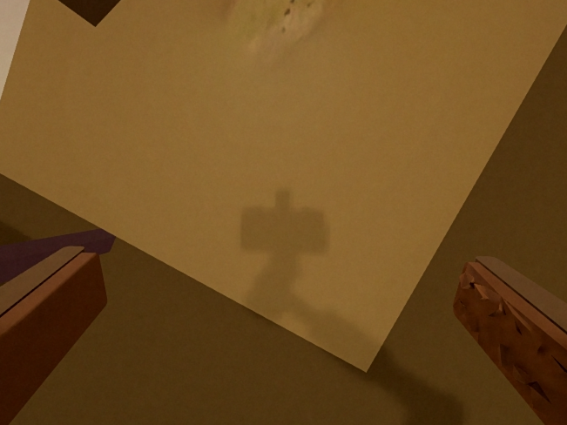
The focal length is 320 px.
Calculate the distance from the surface at 44,371 to the surface at 529,287.
(1) 0.160m
(2) 0.079m
(2)
Estimate, in the real 3D scene, the distance from the surface at 525,328 to the surface at 97,270.
(1) 0.044m
(2) 0.124m
(3) 0.027m
(4) 0.074m
(4)
Checking: how far is the surface at 97,270 from my camera right now?
(1) 0.006m
(2) 0.029m
(3) 0.062m
(4) 0.013m
(3)
What's the range from the camera to the surface at 487,277?
(1) 0.030m
(2) 0.060m
(3) 0.015m
(4) 0.121m
(2)
At what distance from the camera does the surface at 44,371 appear?
(1) 0.014m
(2) 0.048m
(3) 0.026m
(4) 0.008m
(2)
Need depth of the surface at 529,287 from the camera.
(1) 0.055m
(2) 0.086m
(3) 0.135m
(4) 0.211m
(1)
